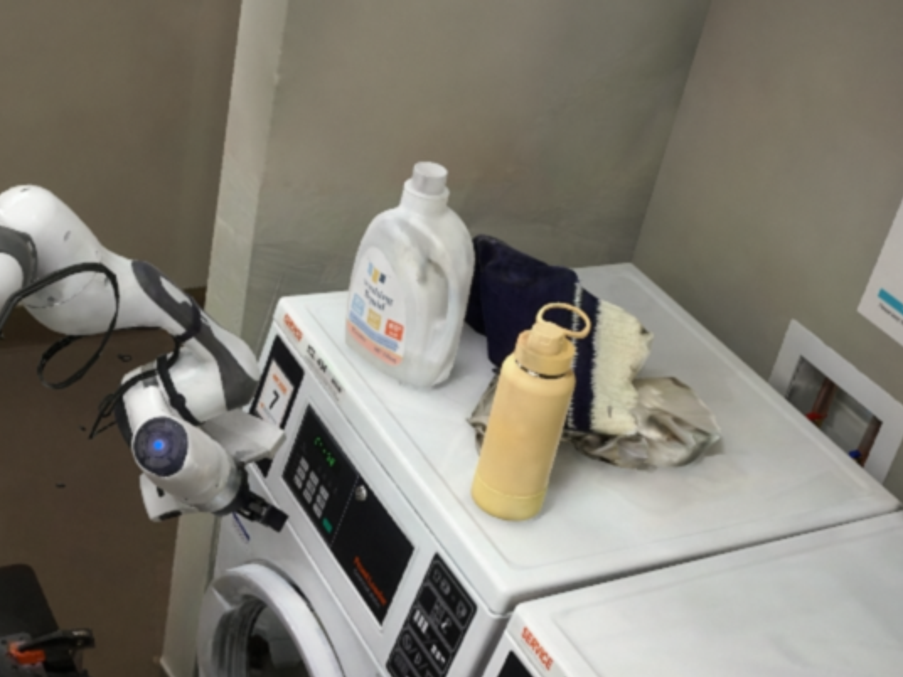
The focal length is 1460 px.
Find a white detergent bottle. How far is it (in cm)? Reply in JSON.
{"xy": [401, 251], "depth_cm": 196.2}
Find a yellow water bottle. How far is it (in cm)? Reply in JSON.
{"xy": [518, 413], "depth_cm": 174.5}
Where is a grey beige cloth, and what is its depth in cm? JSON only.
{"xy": [669, 401], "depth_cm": 204.4}
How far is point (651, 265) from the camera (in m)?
2.631
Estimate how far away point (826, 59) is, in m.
2.204
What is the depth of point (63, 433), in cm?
368.9
